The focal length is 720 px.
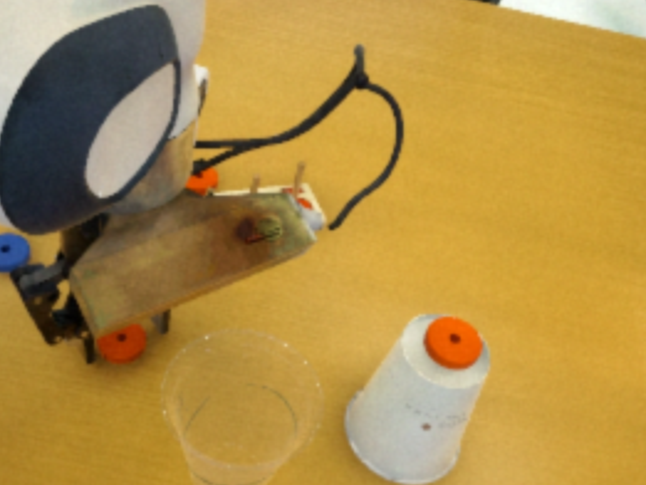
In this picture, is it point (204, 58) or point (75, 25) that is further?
point (204, 58)

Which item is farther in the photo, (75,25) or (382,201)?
(382,201)

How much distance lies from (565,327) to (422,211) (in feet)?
0.582

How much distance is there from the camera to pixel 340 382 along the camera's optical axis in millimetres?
565

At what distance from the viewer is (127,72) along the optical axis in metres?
0.269

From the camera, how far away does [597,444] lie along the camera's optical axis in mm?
570

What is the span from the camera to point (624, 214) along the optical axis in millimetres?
782

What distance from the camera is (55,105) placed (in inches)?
9.72

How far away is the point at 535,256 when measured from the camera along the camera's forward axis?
0.710 metres

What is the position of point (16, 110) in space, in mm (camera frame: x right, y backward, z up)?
(-103, -241, 44)

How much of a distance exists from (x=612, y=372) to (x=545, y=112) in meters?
0.381

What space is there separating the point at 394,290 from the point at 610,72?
543 millimetres

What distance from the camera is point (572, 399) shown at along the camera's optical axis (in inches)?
23.46

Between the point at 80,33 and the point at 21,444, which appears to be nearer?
the point at 80,33

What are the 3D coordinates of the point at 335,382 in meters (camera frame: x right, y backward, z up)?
(0.010, -0.564, -0.111)

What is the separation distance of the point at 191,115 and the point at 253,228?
7.0 cm

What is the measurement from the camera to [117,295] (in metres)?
0.354
